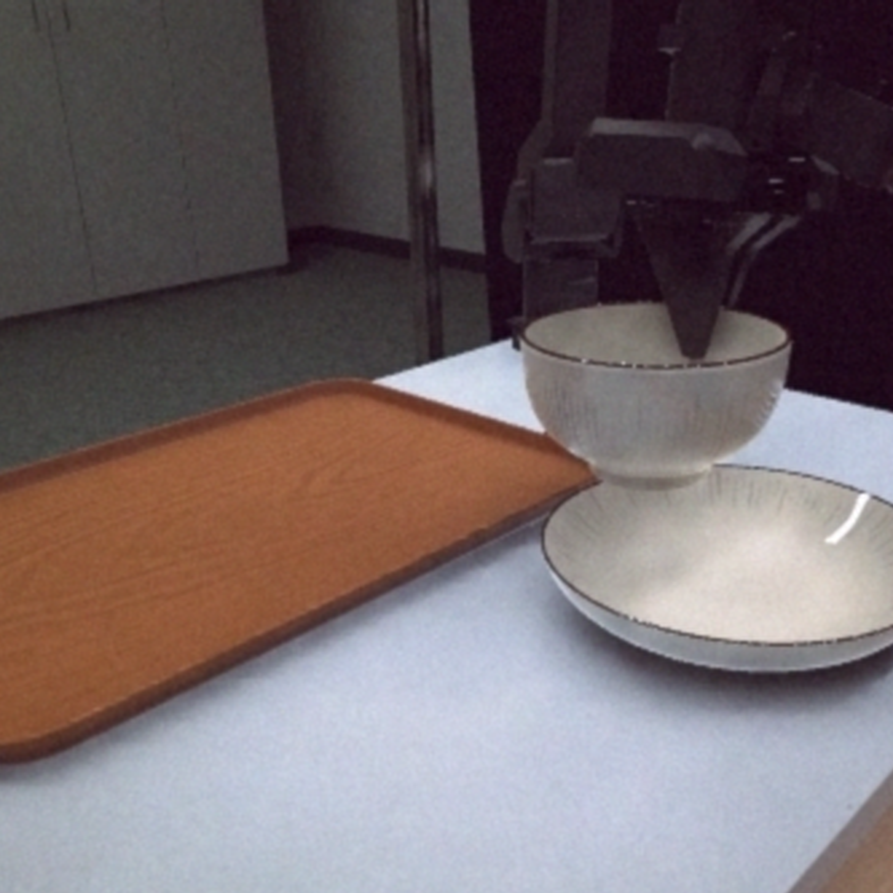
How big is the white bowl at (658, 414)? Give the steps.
Physical size ≈ 10.4 cm
Opposite edges: (528, 395), (780, 395)
Apparent size = 780 - 528 = 252 px
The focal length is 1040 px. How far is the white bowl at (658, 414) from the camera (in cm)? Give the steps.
Distance = focal length * physical size / apparent size = 1040 * 10.4 / 252 = 42.9 cm
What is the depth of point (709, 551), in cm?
51.5
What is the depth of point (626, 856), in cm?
33.5
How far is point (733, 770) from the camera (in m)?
0.37
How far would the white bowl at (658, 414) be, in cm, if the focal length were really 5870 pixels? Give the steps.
Distance = focal length * physical size / apparent size = 5870 * 10.4 / 252 = 242.3 cm
